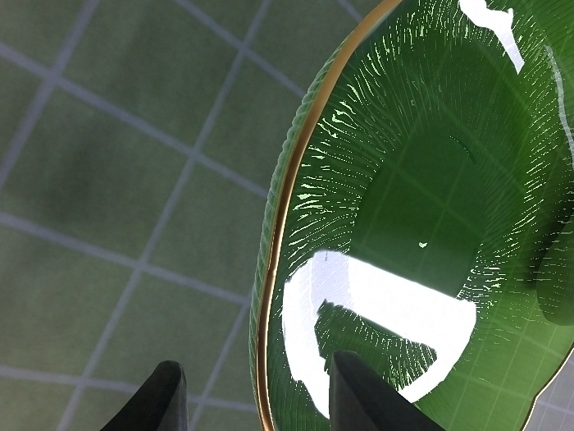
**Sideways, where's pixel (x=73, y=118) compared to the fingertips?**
I'd say 5.2 cm left.

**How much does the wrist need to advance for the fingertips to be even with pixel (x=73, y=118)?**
About 3.1 cm, forward only.

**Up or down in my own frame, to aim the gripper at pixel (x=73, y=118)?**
Move the gripper up.

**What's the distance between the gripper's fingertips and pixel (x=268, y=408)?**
roughly 2.3 cm

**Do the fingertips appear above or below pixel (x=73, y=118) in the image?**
In the image, the fingertips are below pixel (x=73, y=118).

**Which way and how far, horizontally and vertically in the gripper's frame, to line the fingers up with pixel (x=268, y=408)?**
Go 0.2 cm right and 1.8 cm down.

